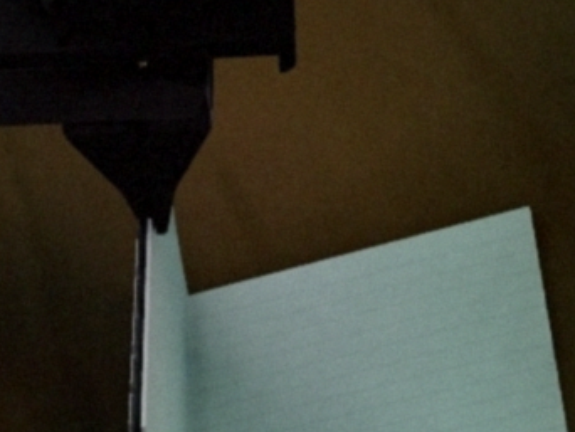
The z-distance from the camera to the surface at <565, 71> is 95.4 centimetres.
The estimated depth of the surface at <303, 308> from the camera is 89.3 centimetres.
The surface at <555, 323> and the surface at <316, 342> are 9.7 centimetres apart.
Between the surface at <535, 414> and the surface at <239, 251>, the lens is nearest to the surface at <535, 414>.
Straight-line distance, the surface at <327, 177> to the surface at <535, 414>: 18.5 centimetres.
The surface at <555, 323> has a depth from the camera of 84.7 centimetres.
